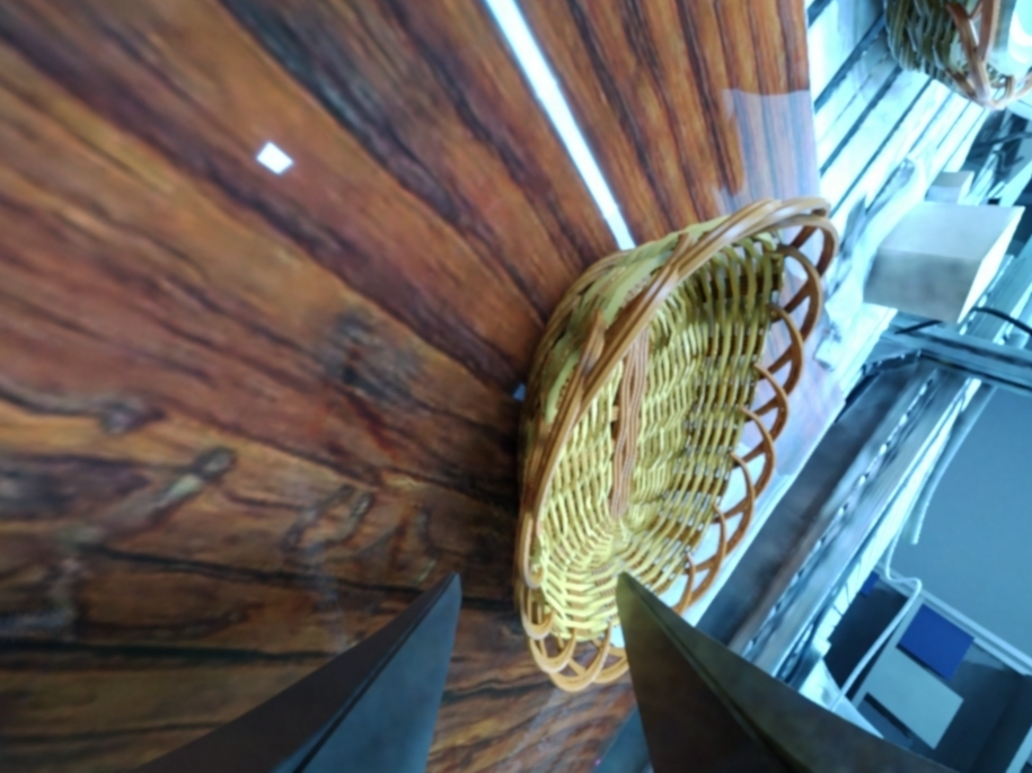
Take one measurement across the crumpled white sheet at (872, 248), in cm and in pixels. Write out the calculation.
Real size ≈ 16.5 cm
Opposite edges: (831, 371), (898, 174)
Size in the image = √((898 - 831)² + (371 - 174)²) = 208 px
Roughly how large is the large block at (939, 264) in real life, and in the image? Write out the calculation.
Real size ≈ 8.5 cm
Opposite edges: (927, 317), (954, 204)
Size in the image = √((954 - 927)² + (317 - 204)²) = 116 px
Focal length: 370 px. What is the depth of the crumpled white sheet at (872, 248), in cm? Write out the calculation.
Depth = focal length · real size / size in the image = 370 · 16.5 / 208 = 29.4 cm
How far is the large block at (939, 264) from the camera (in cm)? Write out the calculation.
Depth = focal length · real size / size in the image = 370 · 8.5 / 116 = 27.1 cm
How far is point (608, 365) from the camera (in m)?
0.08
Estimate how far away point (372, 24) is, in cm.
7.4
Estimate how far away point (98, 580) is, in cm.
8.1
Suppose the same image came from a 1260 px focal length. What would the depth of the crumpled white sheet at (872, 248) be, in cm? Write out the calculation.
Depth = focal length · real size / size in the image = 1260 · 16.5 / 208 = 100.0 cm
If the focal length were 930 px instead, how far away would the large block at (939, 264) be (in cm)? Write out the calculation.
Depth = focal length · real size / size in the image = 930 · 8.5 / 116 = 68.1 cm
